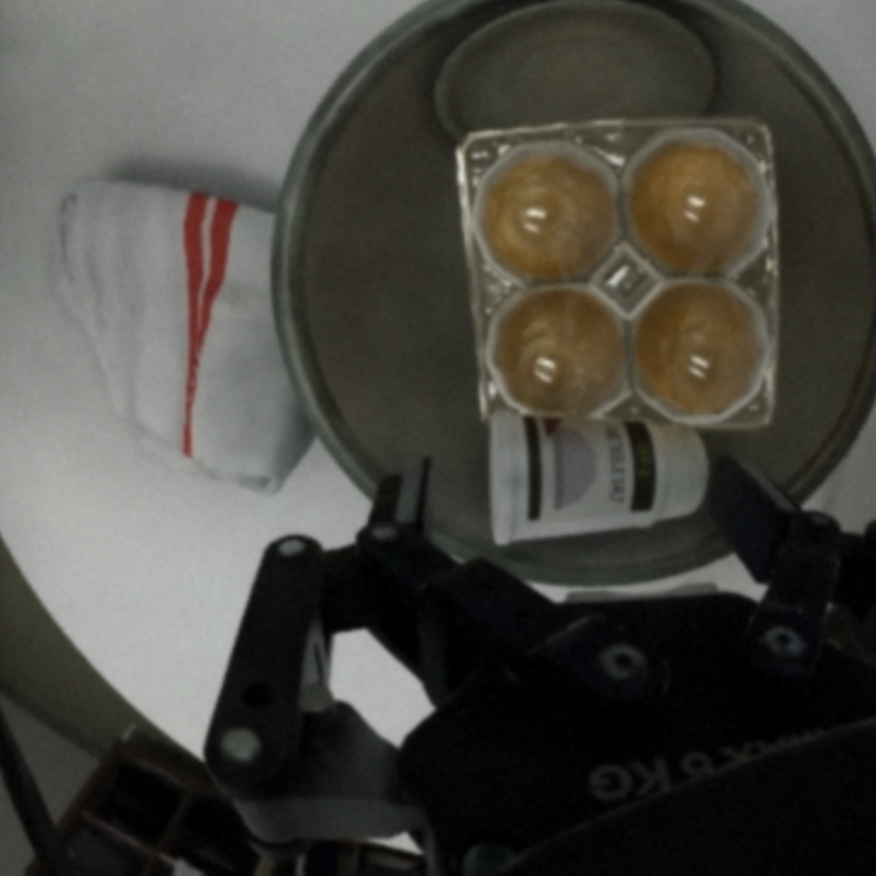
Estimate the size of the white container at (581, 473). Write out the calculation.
Real size ≈ 7.2 cm
Edges: (489, 476), (708, 476)
Apparent size = 708 − 489 = 219 px
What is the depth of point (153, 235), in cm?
21.9
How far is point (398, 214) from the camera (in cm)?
19.7
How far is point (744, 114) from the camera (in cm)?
15.0
